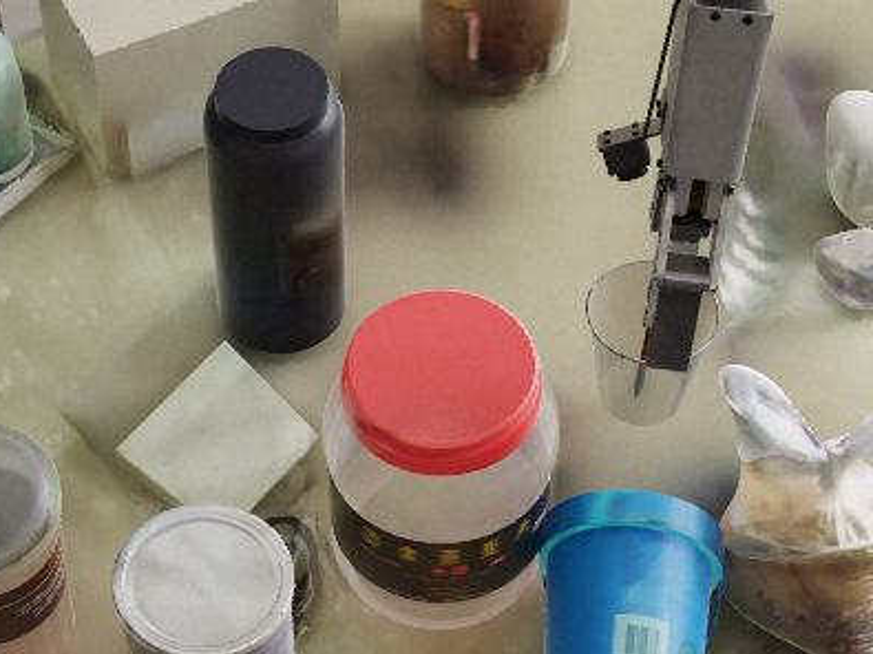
What gripper opening do I need for the black container at pixel (x=261, y=244) in m? Just the number.
=> 0.09
How far does the purple grey canister at pixel (x=186, y=564) lie from the point of view of this shot in m? Just the number.
=> 1.37
